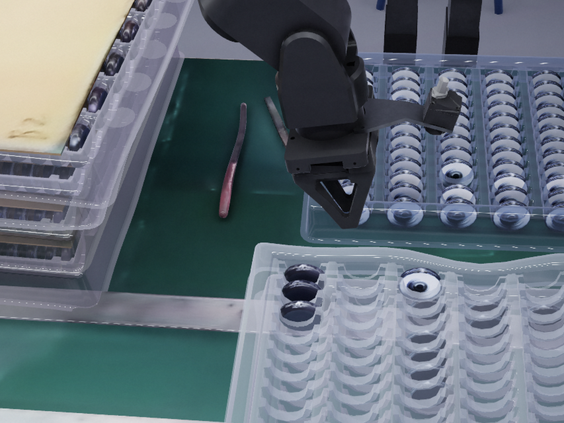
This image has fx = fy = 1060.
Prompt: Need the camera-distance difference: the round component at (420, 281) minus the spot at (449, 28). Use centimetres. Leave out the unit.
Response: -64.4

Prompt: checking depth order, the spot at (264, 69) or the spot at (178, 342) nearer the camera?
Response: spot at (178, 342)

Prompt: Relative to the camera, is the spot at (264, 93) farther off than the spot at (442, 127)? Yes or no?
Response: yes

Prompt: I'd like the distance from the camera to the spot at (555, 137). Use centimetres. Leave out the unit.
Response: 113.9

